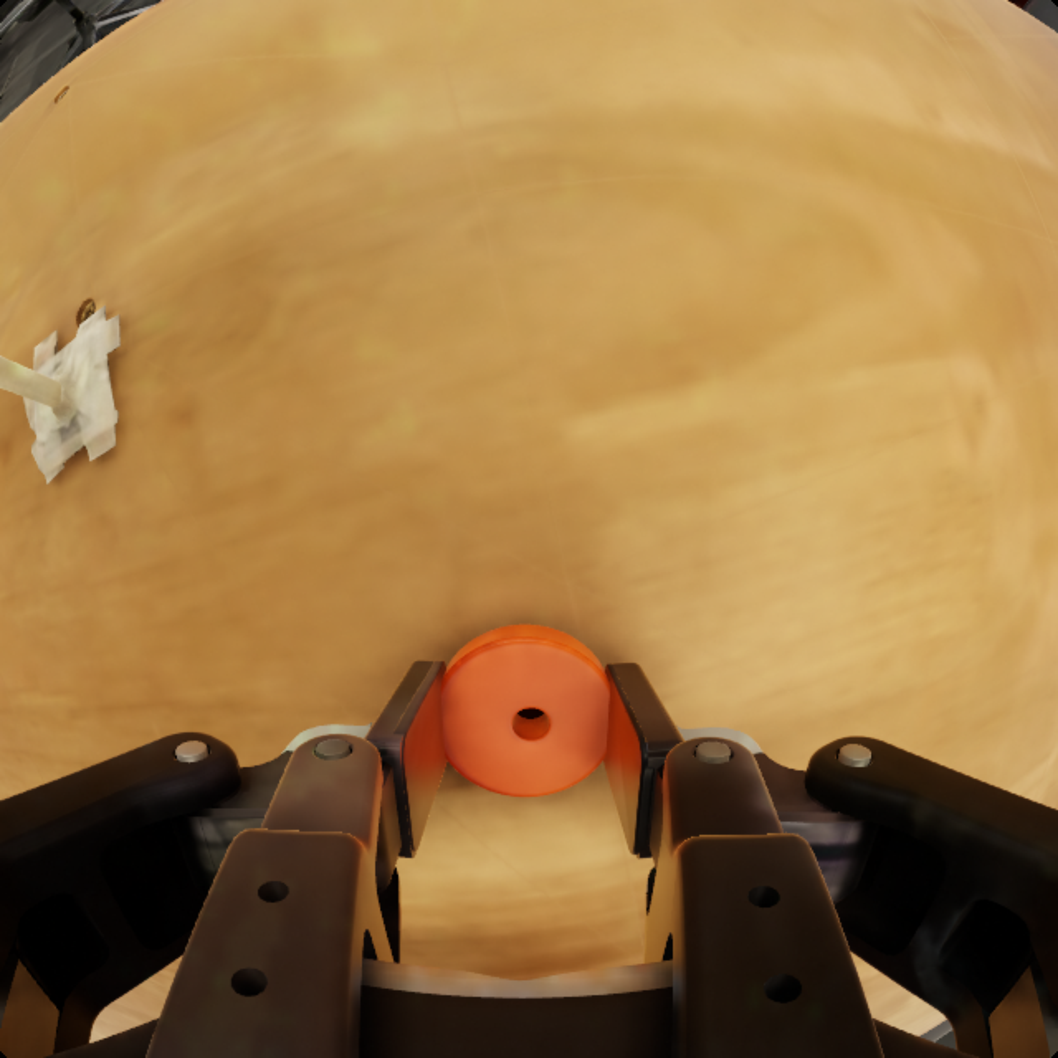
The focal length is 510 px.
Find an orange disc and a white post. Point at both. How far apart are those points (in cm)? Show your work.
Orange disc: pixel (566, 678), depth ≈ 9.4 cm
White post: pixel (88, 419), depth ≈ 9.8 cm
Offset across the image ≈ 13.6 cm
Depth offset = 9.8 - 9.4 = 0.4 cm
Distance = √(offset across the image² + depth offset²) = √(13.6² + 0.4²) = 13.6 cm
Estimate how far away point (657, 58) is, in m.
0.092
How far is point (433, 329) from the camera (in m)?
0.100
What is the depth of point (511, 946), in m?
0.114
